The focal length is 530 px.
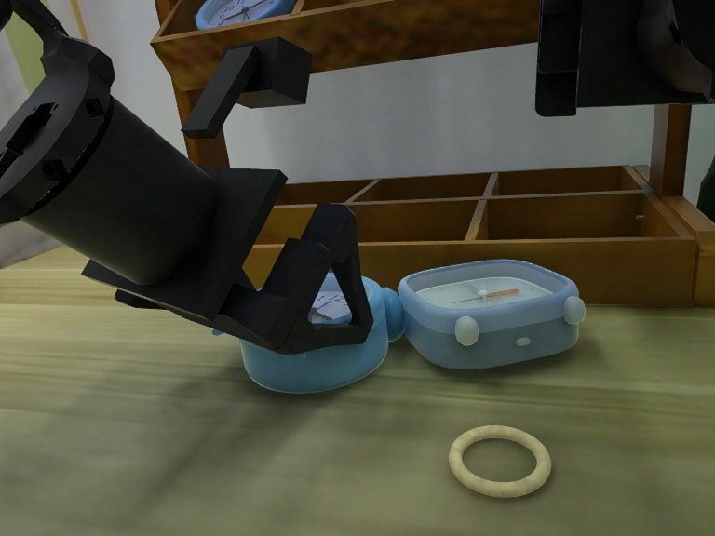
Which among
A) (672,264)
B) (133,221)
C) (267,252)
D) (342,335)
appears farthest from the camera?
(267,252)

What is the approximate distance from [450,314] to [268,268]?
184mm

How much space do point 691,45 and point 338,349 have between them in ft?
0.633

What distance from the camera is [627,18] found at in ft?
0.757

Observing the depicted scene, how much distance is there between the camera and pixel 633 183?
47.8 cm

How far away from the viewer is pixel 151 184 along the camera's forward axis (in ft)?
0.638

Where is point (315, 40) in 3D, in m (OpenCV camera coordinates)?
(-0.033, -0.178, 0.413)

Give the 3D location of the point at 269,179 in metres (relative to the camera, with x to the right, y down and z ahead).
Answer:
(-0.035, -0.036, 0.212)

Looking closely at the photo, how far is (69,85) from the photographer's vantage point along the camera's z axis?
18.7 cm

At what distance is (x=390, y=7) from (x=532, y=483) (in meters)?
0.326

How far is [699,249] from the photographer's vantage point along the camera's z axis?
1.038 ft

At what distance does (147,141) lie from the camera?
19.6 centimetres

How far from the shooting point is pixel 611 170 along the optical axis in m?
0.545

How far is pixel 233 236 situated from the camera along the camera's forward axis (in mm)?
206

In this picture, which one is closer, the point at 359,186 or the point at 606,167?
the point at 606,167

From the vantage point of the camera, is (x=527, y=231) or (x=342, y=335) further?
(x=527, y=231)

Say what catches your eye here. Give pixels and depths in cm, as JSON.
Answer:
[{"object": "light blue square alarm clock", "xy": [496, 291], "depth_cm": 29.4}, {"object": "beige ring", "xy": [459, 467], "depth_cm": 20.9}]

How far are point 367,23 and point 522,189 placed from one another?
0.271 metres
